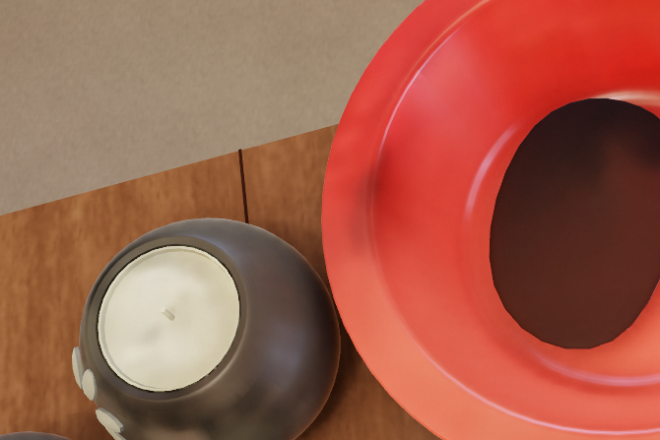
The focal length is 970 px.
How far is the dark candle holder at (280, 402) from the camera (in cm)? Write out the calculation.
Real span ≈ 6.4 cm
Edges: (82, 312), (335, 375)
Span in pixels = sqrt((335 - 82)^2 + (375 - 312)^2) = 261 px
Depth = focal length * real span / span in pixels = 970 * 6.4 / 261 = 23.8 cm
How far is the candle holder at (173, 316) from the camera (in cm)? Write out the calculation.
Real span ≈ 3.6 cm
Edges: (135, 386), (203, 252)
Span in pixels = sqrt((203 - 135)^2 + (386 - 252)^2) = 150 px
Depth = focal length * real span / span in pixels = 970 * 3.6 / 150 = 23.3 cm
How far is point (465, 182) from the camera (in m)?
0.274
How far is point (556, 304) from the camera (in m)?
0.251
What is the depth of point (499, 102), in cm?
27.3
